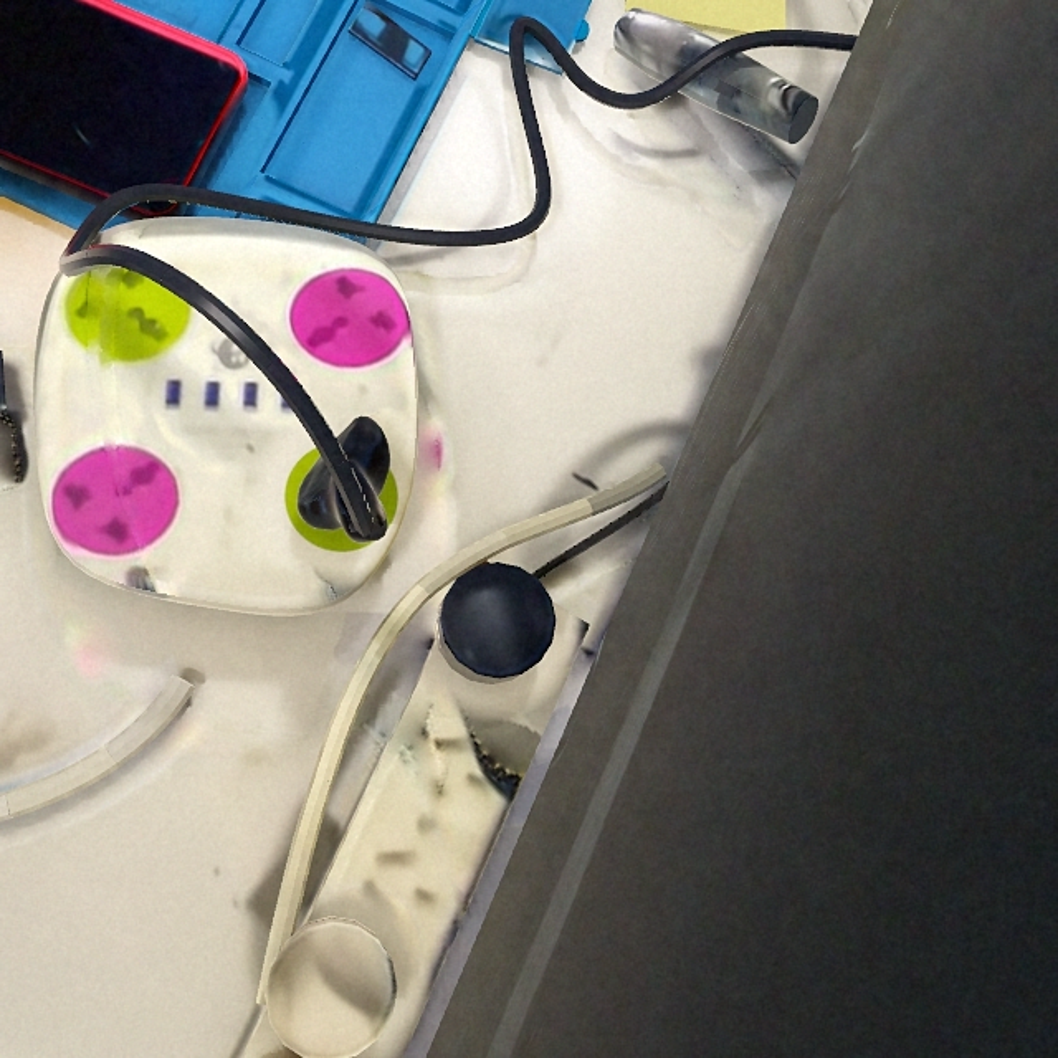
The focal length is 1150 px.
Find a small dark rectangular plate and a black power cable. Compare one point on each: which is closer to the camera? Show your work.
Small dark rectangular plate: pixel (405, 45), depth ≈ 48.5 cm
Black power cable: pixel (200, 298), depth ≈ 31.1 cm
Compare the depths: 31.1 < 48.5
Closer: black power cable
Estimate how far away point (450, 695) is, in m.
0.403
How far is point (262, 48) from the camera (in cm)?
47.5
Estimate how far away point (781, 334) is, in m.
0.329
